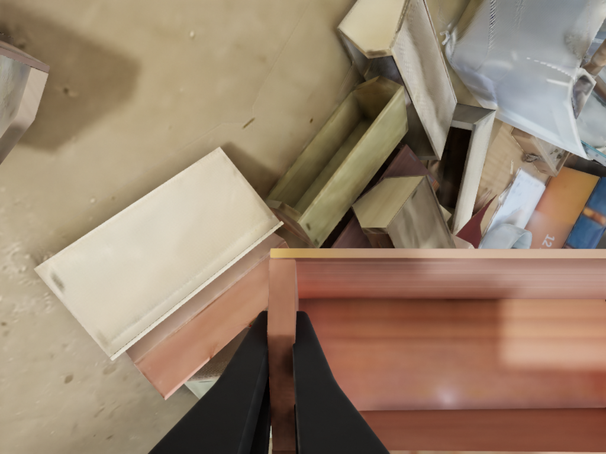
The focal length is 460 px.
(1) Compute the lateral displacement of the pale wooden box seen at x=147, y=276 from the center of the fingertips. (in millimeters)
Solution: Left: 81mm
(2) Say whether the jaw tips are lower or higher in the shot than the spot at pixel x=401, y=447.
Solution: Higher
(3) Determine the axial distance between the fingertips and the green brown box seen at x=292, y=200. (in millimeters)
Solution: Approximately 223mm
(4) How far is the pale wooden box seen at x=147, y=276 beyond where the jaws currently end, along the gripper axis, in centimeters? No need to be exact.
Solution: Approximately 11cm
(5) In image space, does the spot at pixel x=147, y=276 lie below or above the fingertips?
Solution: Above
